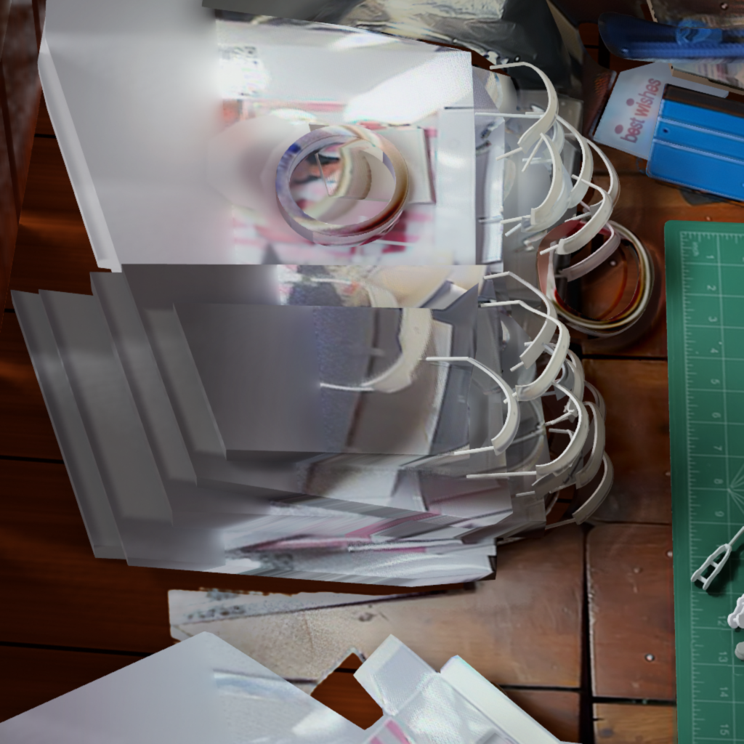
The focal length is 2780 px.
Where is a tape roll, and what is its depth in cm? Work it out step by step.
Pixel: (333, 237)
Edges: (275, 186), (409, 186)
Apparent size = 409 - 275 = 134 px
True size ≈ 8.9 cm
Depth = focal length · true size / apparent size = 2780 · 8.9 / 134 = 184.6 cm
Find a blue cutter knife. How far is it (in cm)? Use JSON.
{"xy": [642, 35], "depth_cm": 198.2}
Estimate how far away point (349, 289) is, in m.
1.809
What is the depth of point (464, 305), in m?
1.788
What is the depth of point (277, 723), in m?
1.686
